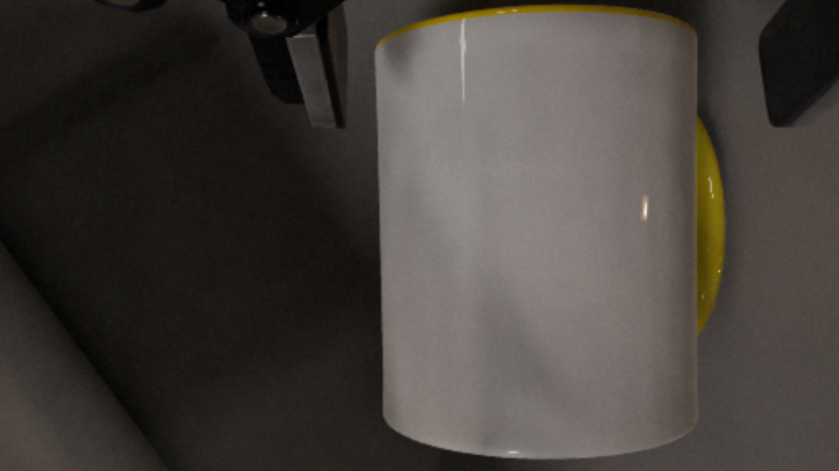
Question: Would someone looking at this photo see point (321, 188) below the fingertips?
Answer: Yes.

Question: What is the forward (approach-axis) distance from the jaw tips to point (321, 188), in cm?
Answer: Something like 6.6 centimetres.

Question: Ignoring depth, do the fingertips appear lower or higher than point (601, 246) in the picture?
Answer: In the picture, the fingertips appear higher than point (601, 246).

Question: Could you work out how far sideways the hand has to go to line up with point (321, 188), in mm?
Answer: Approximately 56 millimetres to the left.

